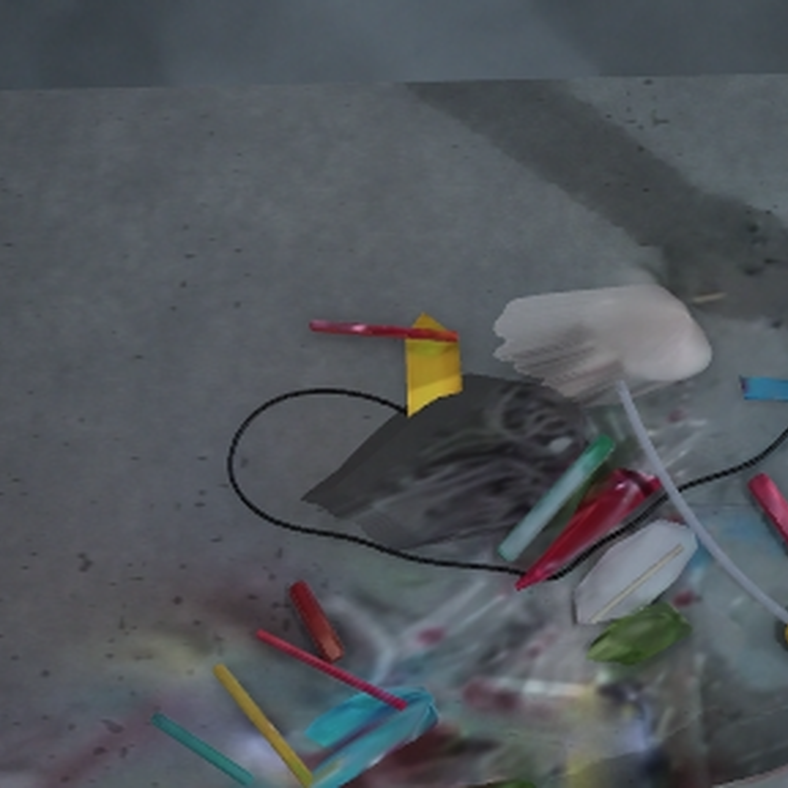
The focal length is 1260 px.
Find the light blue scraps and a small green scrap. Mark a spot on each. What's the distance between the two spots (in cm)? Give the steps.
Light blue scraps: at (373, 726), depth ≈ 83.2 cm
Small green scrap: at (655, 627), depth ≈ 83.2 cm
Gap in the image plane ≈ 19.7 cm
Depth gap = 83.2 − 83.2 = 0.0 cm
Distance = √(gap in the image plane² + depth gap²) = √(19.7² + 0.0²) = 19.7 cm
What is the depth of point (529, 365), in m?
0.915
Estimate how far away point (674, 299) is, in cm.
91.4
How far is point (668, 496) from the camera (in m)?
0.870
